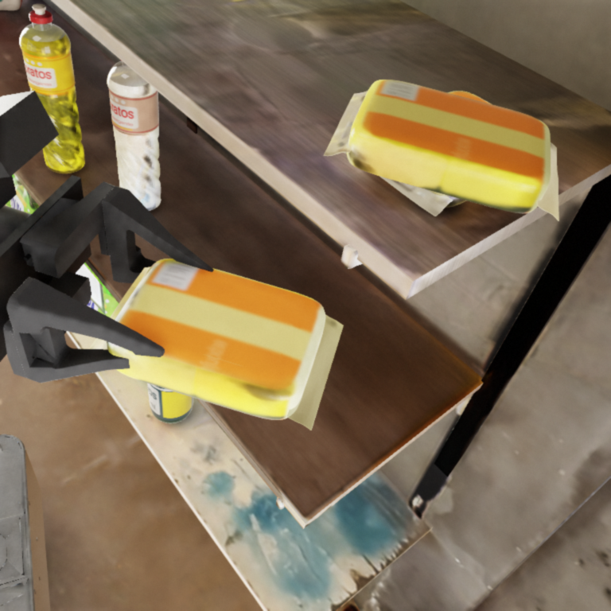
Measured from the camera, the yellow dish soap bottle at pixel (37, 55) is 0.790 metres away.
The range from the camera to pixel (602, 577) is 0.773 metres.
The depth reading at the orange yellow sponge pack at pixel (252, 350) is 0.334 metres.
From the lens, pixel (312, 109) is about 0.448 metres away.
